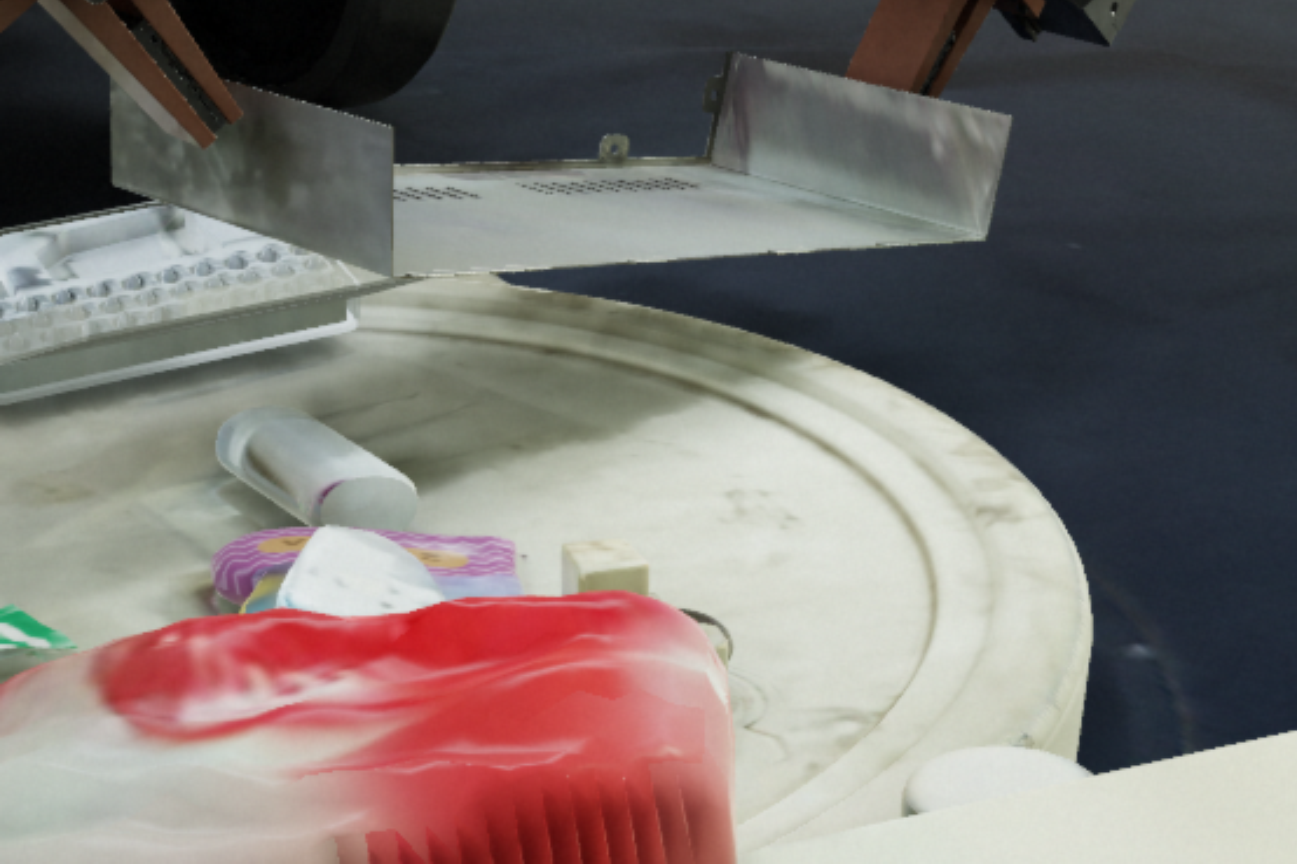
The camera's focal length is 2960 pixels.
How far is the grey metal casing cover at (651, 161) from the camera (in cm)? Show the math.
Physical size ≈ 27.7 cm
Opposite edges: (112, 184), (1006, 147)
Size in the image = sqrt((1006 - 112)^2 + (184 - 147)^2) = 895 px
Distance from the camera = focal length * physical size / size in the image = 2960 * 27.7 / 895 = 91.6 cm
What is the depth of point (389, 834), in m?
0.450
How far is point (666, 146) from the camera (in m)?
1.234
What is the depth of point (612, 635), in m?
0.512
